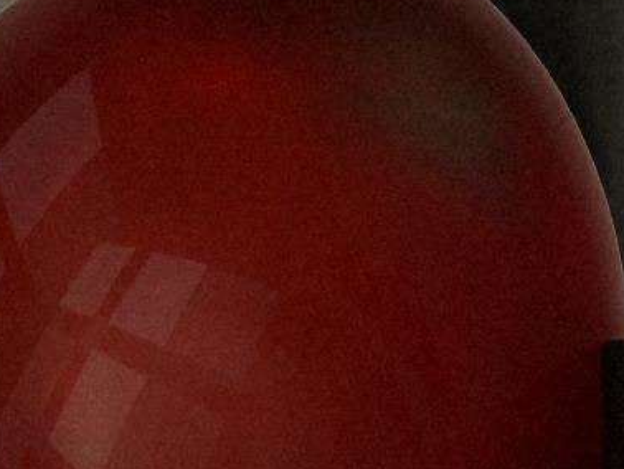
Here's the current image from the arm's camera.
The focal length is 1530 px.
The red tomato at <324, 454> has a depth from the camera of 0.089 meters.
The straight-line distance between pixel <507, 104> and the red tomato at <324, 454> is 0.028 meters.
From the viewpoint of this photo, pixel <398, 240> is 0.094 meters away.
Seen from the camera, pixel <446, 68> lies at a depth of 0.100 meters.
